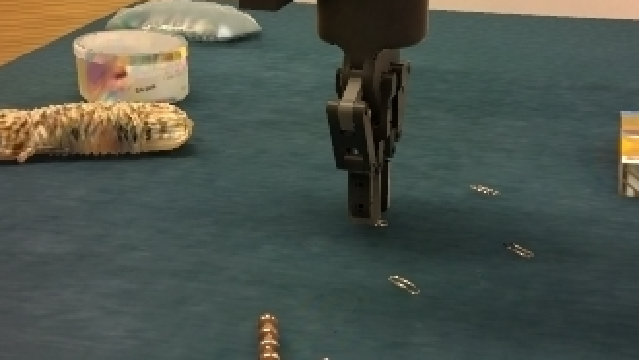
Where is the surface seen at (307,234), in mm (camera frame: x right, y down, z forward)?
(-8, 38, 903)

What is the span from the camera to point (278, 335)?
0.749m

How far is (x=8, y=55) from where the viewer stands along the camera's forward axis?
2487 millimetres

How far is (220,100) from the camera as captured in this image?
1238mm

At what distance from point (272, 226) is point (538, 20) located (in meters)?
0.790

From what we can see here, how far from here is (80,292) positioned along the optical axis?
80.6 centimetres

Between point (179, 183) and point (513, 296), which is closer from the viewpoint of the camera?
point (513, 296)

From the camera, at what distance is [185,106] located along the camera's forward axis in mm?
1217

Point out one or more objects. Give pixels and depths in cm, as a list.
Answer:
- beaded rod (270,333): 73.0 cm

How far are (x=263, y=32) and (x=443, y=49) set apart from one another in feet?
0.719

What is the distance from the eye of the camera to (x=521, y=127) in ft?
3.802

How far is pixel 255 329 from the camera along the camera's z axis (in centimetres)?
75.6

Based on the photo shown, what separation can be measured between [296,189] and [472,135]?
0.695ft

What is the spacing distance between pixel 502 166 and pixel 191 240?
288 mm

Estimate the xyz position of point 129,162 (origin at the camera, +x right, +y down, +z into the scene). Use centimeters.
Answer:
(-15.2, -1.4, 105.4)

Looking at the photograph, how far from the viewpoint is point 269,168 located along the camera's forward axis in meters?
1.042

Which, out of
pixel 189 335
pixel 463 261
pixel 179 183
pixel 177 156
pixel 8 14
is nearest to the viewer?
pixel 189 335
